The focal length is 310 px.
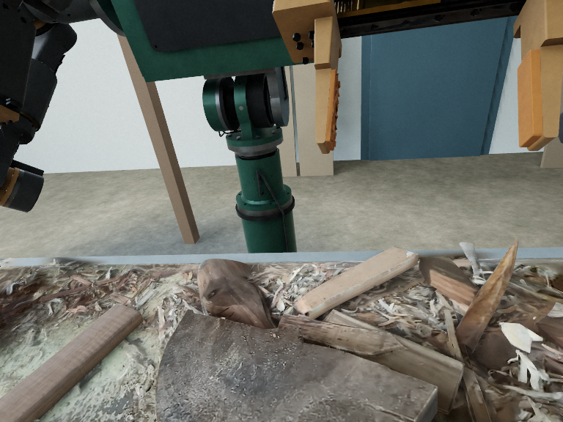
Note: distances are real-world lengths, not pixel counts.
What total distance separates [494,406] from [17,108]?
481 mm

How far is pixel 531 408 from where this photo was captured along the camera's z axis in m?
0.241

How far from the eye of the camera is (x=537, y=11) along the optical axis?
0.388 ft

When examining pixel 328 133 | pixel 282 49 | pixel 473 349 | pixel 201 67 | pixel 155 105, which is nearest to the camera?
pixel 328 133

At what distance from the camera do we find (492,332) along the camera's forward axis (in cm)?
30.0

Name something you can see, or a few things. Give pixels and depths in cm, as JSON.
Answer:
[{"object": "wood offcut", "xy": [454, 283], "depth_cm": 32.5}, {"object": "brown wood strip", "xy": [93, 338], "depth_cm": 36.9}, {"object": "wood shavings", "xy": [81, 288], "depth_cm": 47.2}, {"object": "light tan wood strip", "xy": [374, 268], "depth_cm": 35.8}]

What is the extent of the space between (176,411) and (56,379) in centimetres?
18.3

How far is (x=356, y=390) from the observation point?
21.8 centimetres

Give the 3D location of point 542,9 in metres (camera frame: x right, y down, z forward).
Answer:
(0.097, -0.075, 0.114)

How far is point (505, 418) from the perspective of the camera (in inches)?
9.59

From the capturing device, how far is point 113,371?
347mm

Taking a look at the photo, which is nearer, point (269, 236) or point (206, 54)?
point (206, 54)

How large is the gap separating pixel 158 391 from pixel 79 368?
0.144m

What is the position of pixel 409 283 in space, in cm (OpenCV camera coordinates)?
(15.4, 8.8, 37.1)

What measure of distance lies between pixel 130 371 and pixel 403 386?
0.289 m

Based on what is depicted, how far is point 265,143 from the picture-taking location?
62.5 cm

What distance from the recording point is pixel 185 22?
1.572ft

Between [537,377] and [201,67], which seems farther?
[201,67]
